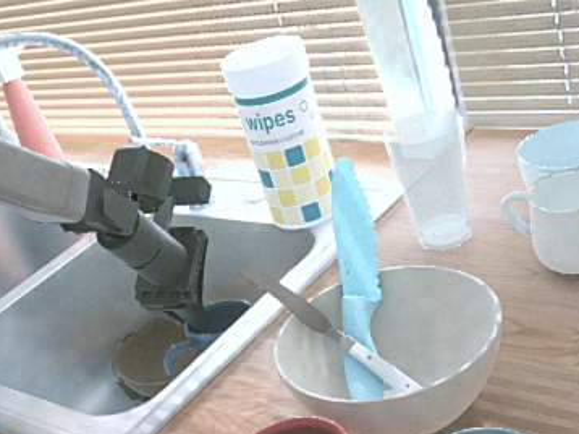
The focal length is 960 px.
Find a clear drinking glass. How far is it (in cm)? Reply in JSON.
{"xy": [434, 185], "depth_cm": 101.5}
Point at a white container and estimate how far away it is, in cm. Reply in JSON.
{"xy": [300, 195], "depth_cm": 116.1}
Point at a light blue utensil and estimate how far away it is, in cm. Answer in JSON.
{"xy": [351, 243], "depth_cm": 91.2}
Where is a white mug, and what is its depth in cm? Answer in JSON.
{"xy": [573, 204], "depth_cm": 98.1}
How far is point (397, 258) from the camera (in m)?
1.078
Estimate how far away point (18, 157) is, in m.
0.903
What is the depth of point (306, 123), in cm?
112.6
